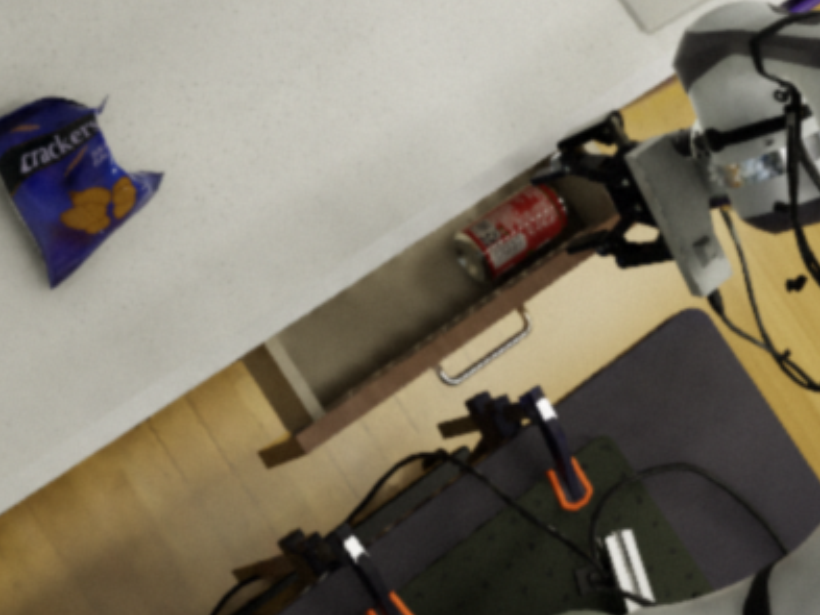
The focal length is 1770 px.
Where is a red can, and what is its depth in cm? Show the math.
Location: (528, 224)
Edge pixels: (462, 264), (560, 198)
Apparent size = sqrt((560 - 462)**2 + (264 - 198)**2) = 118 px
Actual size ~ 11.4 cm
Distance = focal length * actual size / apparent size = 1770 * 11.4 / 118 = 171.0 cm
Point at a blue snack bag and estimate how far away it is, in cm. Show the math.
Location: (53, 169)
Edge pixels: (29, 102), (110, 235)
Apparent size = sqrt((110 - 29)**2 + (235 - 102)**2) = 156 px
Actual size ~ 12.4 cm
Distance = focal length * actual size / apparent size = 1770 * 12.4 / 156 = 140.7 cm
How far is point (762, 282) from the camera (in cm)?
261.6
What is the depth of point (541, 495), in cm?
147.2
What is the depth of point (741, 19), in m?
1.33
